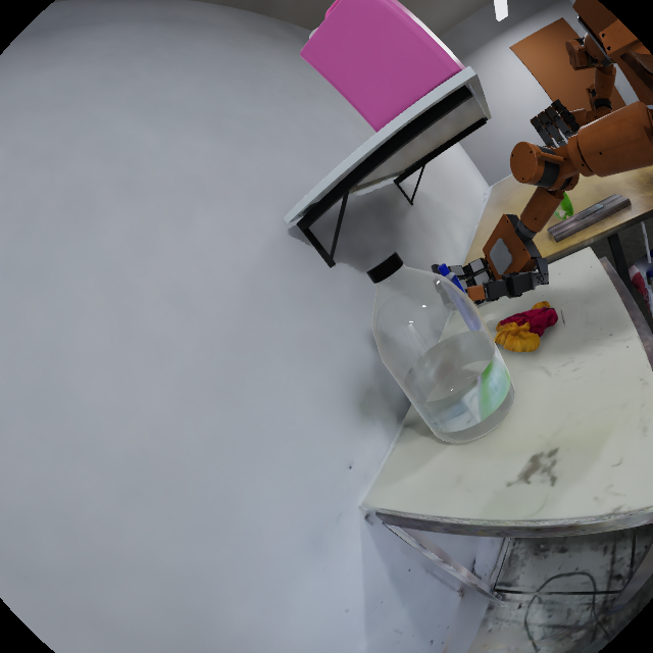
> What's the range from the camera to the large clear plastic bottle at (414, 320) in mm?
approximately 334 mm
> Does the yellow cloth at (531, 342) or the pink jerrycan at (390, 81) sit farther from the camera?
the yellow cloth
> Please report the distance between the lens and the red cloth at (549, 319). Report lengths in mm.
approximately 435 mm
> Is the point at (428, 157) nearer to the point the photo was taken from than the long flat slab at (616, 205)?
no
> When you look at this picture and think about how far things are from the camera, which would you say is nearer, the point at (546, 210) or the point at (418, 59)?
the point at (418, 59)
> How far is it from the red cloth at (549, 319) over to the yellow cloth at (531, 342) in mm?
approximately 69 mm
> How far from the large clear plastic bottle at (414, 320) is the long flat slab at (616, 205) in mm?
approximately 770 mm
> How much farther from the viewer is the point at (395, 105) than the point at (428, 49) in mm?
approximately 79 mm
